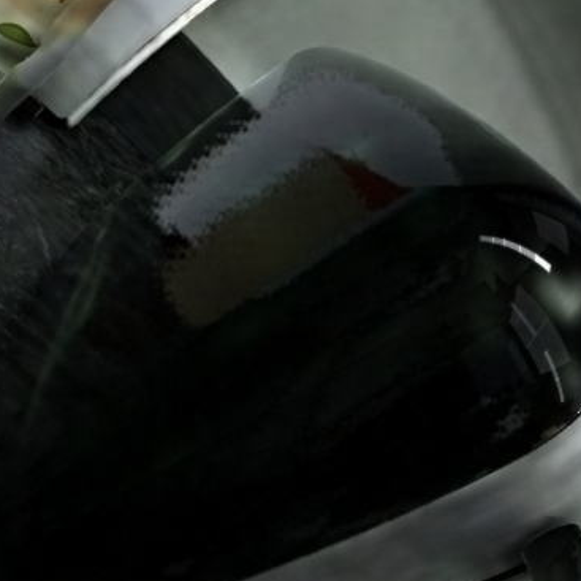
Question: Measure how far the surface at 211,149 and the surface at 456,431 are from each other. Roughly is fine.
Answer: 14 cm

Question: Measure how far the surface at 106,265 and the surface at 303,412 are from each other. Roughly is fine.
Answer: 12 cm

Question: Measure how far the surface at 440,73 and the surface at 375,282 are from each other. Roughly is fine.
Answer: 45 cm

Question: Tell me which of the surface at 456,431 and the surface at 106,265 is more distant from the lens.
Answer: the surface at 106,265

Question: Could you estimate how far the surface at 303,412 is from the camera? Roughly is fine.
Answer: 8 cm

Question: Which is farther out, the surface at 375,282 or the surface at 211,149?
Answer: the surface at 211,149

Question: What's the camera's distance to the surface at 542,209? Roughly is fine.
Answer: 8 cm

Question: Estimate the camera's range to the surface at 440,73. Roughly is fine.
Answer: 46 cm

